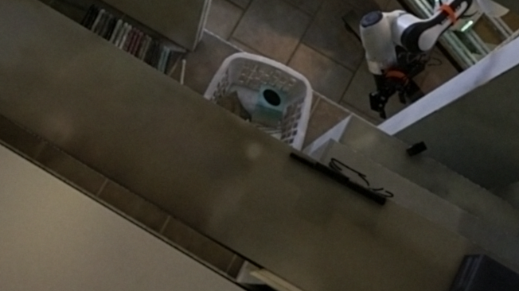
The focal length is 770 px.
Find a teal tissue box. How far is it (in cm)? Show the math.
Position in the image: (263, 113)
Edges: (263, 125), (274, 87)
Apparent span = sqrt((274 - 263)^2 + (125 - 87)^2) = 40 px
Actual span ≈ 16.9 cm
Depth = focal length * actual span / apparent span = 770 * 16.9 / 40 = 325.3 cm
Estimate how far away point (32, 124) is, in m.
1.99
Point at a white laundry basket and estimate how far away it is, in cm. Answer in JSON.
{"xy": [236, 66], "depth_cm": 322.1}
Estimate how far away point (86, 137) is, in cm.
199.4
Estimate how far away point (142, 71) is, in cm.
205.5
